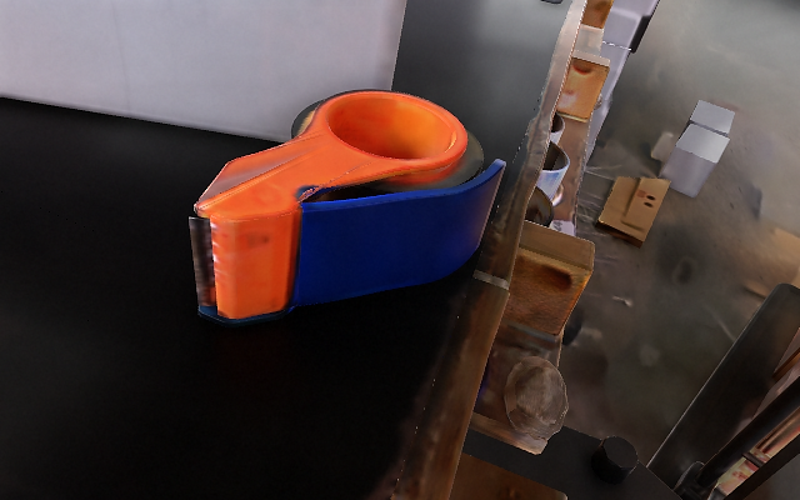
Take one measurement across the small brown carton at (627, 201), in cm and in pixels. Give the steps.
Physical size ≈ 16.9 cm
Opposite edges: (610, 193), (656, 215)
Size in the image = √((656 − 610)² + (215 − 193)²) = 51 px
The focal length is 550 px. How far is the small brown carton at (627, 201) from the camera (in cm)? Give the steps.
Distance = focal length × physical size ÷ size in the image = 550 × 16.9 ÷ 51 = 182.3 cm
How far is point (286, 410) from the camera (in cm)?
22.2
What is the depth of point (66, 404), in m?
0.21
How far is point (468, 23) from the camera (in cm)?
63.7
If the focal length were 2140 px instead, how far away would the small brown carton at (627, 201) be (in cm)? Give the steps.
Distance = focal length × physical size ÷ size in the image = 2140 × 16.9 ÷ 51 = 709.1 cm
